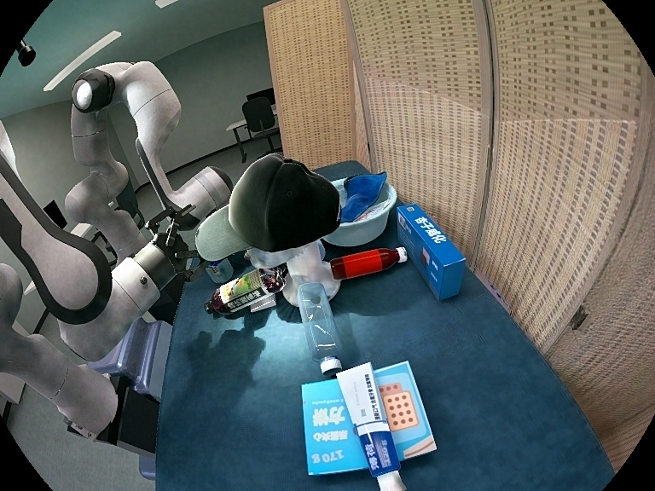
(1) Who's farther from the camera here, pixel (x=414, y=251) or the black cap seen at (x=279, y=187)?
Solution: pixel (x=414, y=251)
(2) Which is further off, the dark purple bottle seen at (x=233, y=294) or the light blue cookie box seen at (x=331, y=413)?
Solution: the dark purple bottle
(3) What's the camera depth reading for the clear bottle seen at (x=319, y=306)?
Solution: about 44.3 cm
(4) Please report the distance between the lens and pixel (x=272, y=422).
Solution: about 33.5 cm
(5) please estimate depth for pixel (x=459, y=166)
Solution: about 68.0 cm
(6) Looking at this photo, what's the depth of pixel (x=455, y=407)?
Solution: about 29.5 cm
